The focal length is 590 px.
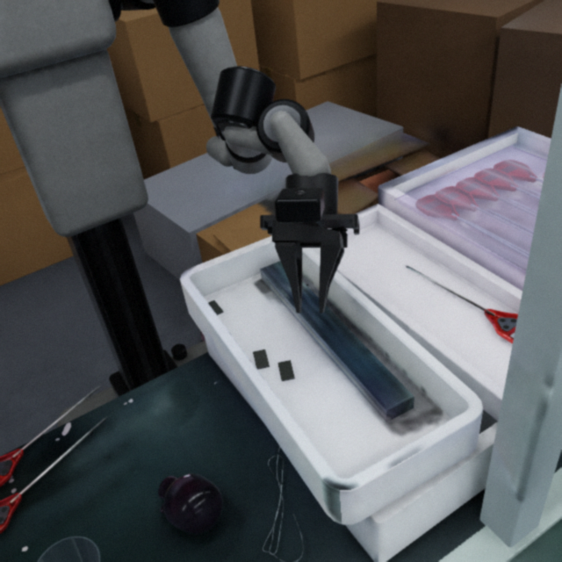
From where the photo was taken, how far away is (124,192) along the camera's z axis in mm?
1003

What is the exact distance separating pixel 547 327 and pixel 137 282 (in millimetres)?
961

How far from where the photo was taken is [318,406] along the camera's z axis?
62.9 centimetres

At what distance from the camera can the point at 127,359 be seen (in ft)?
4.370

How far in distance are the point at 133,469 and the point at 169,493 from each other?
0.336 ft

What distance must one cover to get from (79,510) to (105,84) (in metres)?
0.606

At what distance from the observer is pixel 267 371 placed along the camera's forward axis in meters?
0.676

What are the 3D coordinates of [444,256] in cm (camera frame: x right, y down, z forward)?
(21.7, -3.2, 78.4)

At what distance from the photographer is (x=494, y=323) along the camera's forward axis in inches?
27.14

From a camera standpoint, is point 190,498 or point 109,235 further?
point 109,235

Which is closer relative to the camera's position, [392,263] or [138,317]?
[392,263]

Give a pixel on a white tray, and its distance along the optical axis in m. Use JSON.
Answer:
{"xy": [382, 453], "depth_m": 0.575}

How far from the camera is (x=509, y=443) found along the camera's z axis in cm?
51.2

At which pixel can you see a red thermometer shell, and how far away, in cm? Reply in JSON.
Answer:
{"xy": [15, 455], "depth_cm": 72.6}

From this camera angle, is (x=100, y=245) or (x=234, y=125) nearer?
(x=234, y=125)

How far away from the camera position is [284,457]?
69.2 centimetres

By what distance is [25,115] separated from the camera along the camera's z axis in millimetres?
860

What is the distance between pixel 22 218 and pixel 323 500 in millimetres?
2061

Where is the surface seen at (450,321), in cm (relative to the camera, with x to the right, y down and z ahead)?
(20.4, 4.9, 71.0)
